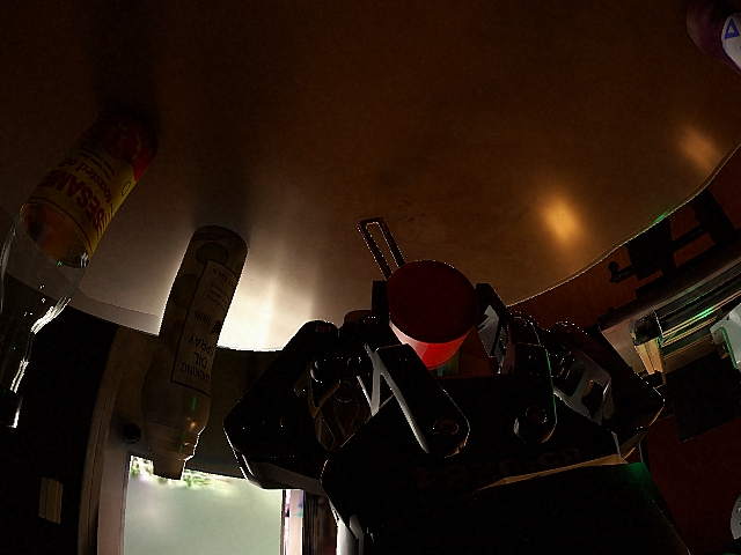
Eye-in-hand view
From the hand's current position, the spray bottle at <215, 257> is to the left.
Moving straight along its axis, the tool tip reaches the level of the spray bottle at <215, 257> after 3 inches.
